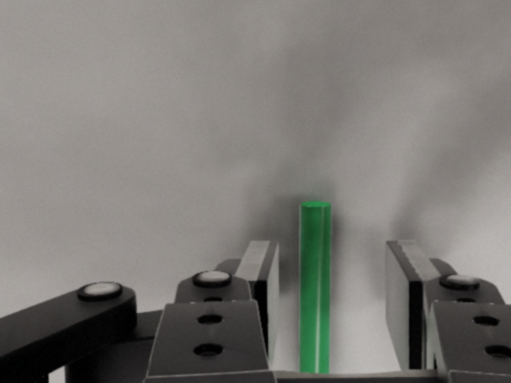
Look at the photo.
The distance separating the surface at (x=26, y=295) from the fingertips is 7.9 cm.
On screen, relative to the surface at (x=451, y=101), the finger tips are lower.
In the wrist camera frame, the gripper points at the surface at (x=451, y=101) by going up.
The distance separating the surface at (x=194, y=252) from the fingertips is 3.5 cm.
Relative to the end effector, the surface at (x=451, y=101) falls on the right.
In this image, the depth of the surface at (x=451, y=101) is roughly 14.9 cm.
